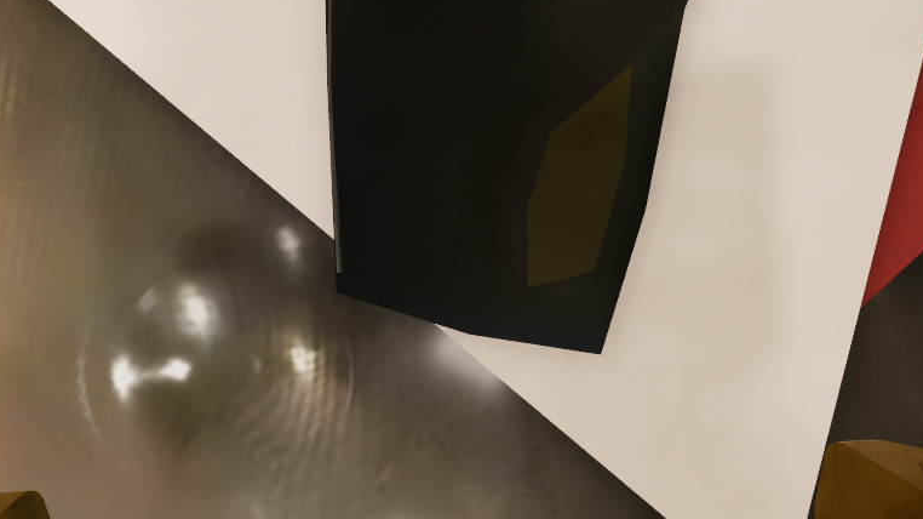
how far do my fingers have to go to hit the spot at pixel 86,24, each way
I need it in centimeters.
Left: 7.5 centimeters / up: 3.9 centimeters / forward: 10.2 centimeters.

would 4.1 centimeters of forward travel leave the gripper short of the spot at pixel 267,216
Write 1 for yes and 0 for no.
1

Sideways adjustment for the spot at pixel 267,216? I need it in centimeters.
Left: 3.6 centimeters.

